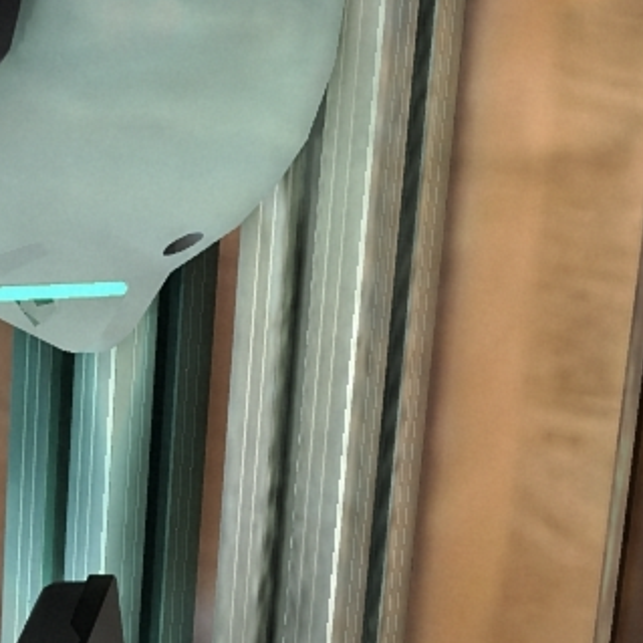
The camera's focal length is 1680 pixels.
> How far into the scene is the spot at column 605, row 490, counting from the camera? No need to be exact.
0.40 meters
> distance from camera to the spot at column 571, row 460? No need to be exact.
0.40 meters
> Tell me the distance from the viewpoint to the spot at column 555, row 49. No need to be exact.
0.40 meters
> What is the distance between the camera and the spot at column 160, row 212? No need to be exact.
0.39 meters
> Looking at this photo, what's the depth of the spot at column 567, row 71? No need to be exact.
0.39 meters
